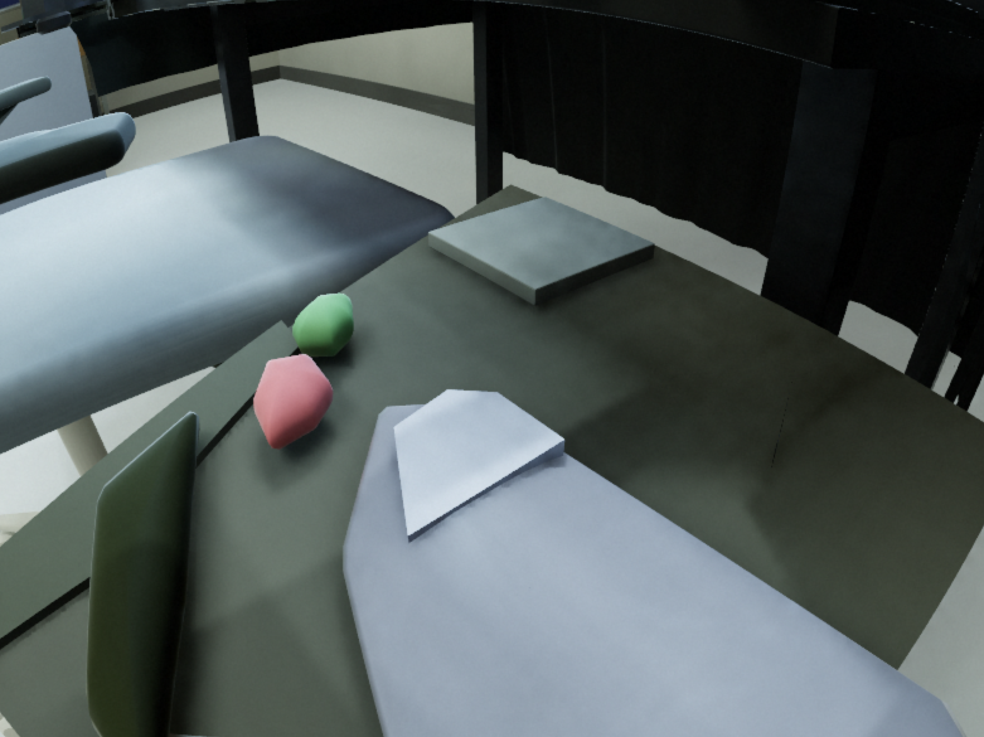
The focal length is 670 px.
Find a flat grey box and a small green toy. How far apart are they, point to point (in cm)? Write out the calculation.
Flat grey box: pixel (504, 246), depth: about 42.4 cm
Small green toy: pixel (321, 325), depth: about 32.9 cm
Gap across the image: about 11.6 cm
Depth gap = 42.4 - 32.9 = 9.5 cm
Total distance = sqrt(gap across the image^2 + depth gap^2) = sqrt(11.6^2 + 9.5^2) = 15.0 cm
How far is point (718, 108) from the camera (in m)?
1.07
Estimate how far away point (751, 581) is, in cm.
21.5
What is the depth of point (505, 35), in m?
1.39
